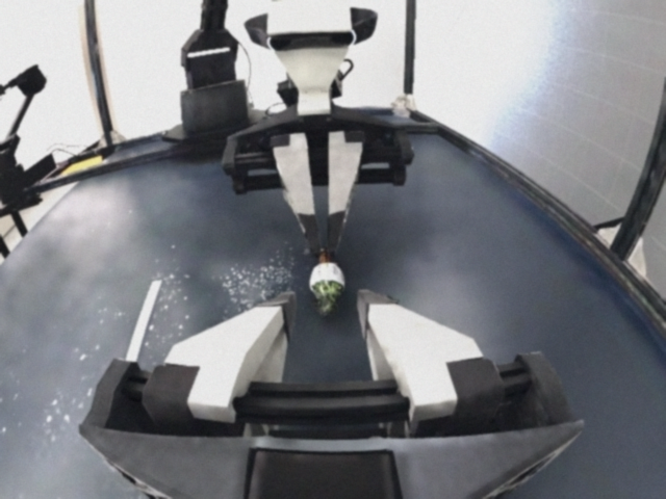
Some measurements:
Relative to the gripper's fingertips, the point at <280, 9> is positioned 0.031 m to the left, 0.171 m up and 0.086 m forward.
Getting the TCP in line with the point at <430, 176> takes 0.135 m to the right and 0.015 m up.
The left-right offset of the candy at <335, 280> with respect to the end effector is 0.005 m to the right.
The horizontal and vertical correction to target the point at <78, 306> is 0.221 m to the left and 0.036 m down.
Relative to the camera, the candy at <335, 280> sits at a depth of 0.185 m.
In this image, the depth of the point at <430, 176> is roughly 0.375 m.
